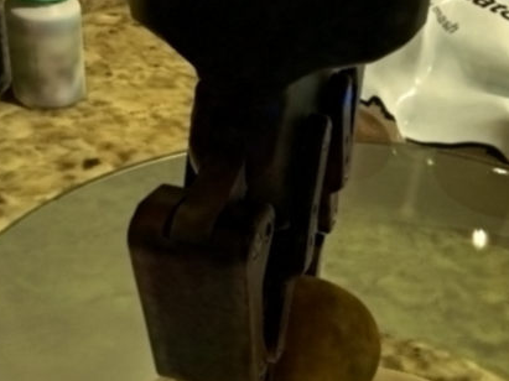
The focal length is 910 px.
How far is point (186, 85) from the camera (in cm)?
64.2
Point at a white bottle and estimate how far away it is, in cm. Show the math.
Location: (36, 24)
Opposite edges: (42, 1), (48, 109)
Span in pixels = √((48 − 42)² + (109 − 1)²) = 108 px
True span ≈ 6.9 cm
Distance = focal length × true span ÷ span in pixels = 910 × 6.9 ÷ 108 = 58.1 cm
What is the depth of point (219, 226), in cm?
19.4
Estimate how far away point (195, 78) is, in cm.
65.2
